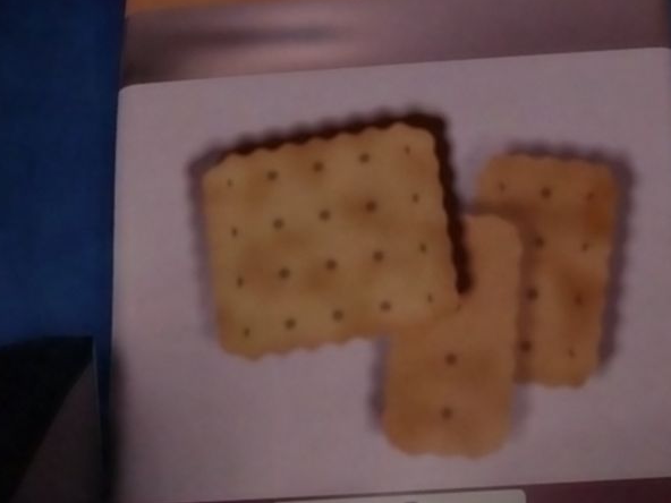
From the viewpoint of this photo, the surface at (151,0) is 9.3 centimeters away.
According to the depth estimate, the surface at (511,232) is 8.5 centimeters from the camera.
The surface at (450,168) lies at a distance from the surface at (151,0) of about 3.1 centimeters.
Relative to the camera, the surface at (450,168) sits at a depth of 8.7 centimeters.
